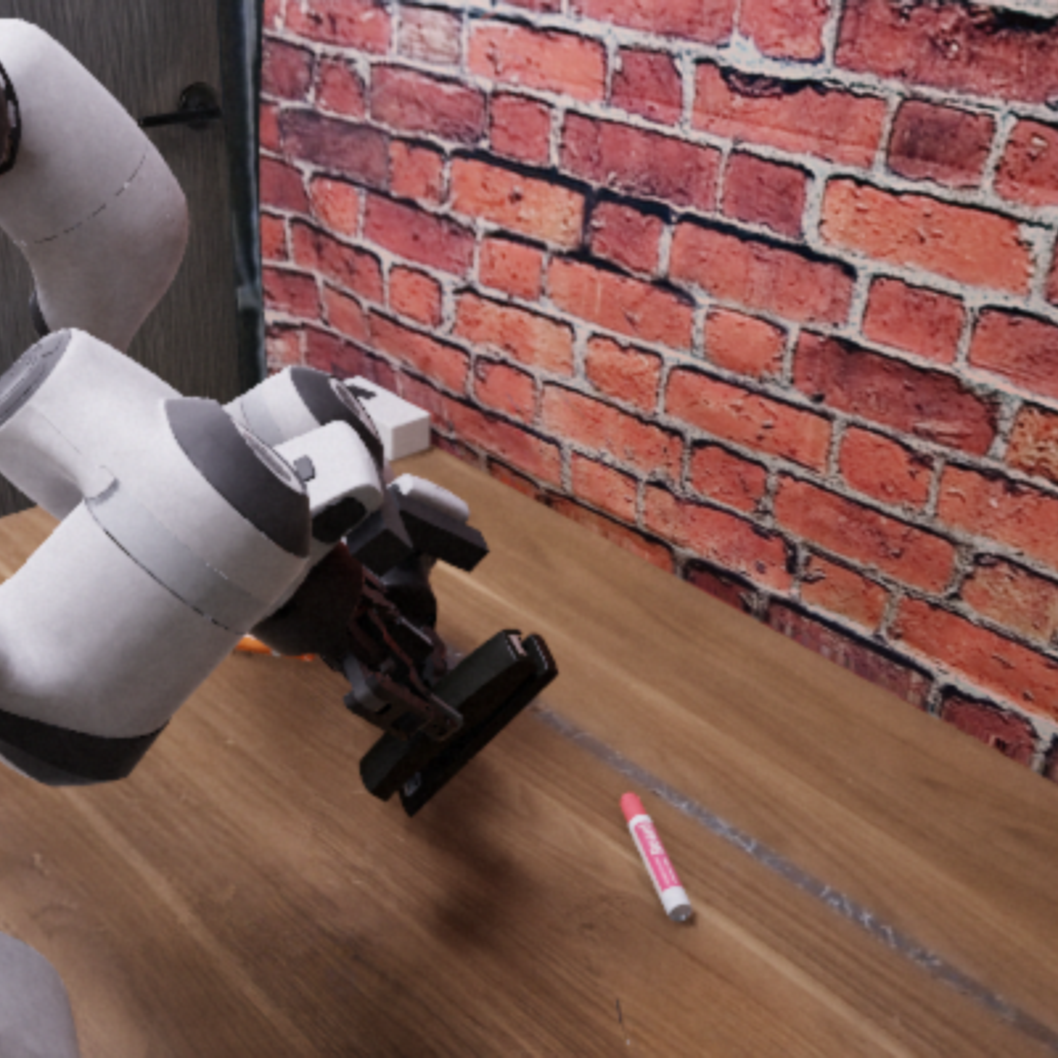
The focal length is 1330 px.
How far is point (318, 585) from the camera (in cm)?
73.4
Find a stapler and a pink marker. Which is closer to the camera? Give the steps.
Stapler: pixel (517, 665), depth ≈ 84.9 cm
Pink marker: pixel (657, 866), depth ≈ 97.7 cm
Depths: 84.9 < 97.7
Closer: stapler
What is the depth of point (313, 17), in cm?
146.5
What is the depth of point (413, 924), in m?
0.94
